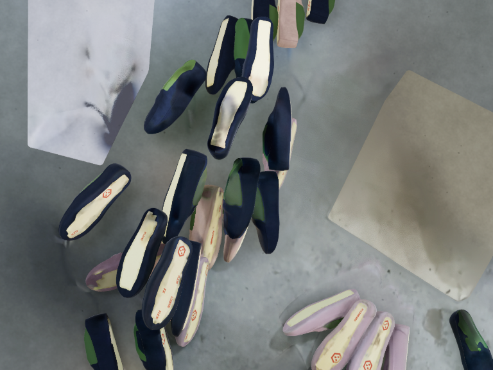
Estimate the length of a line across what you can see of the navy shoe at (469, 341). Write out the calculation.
True size ~ 7.4 cm
Opposite edges: (457, 345), (482, 337)
Apparent size = sqrt((482 - 457)**2 + (345 - 337)**2) = 26 px
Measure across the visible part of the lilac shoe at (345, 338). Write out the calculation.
True size ~ 7.9 cm
Opposite edges: (333, 330), (357, 346)
Apparent size = sqrt((357 - 333)**2 + (346 - 330)**2) = 29 px
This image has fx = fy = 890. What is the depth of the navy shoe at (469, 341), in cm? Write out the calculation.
Depth = focal length * true size / apparent size = 890 * 7.4 / 26 = 253.3 cm
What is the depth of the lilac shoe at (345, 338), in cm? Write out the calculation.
Depth = focal length * true size / apparent size = 890 * 7.9 / 29 = 242.4 cm
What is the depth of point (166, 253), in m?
2.32
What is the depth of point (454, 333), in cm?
254.2
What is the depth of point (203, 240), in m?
2.44
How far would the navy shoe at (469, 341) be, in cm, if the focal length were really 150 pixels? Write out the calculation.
Depth = focal length * true size / apparent size = 150 * 7.4 / 26 = 42.7 cm
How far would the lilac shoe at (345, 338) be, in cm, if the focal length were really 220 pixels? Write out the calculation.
Depth = focal length * true size / apparent size = 220 * 7.9 / 29 = 59.9 cm
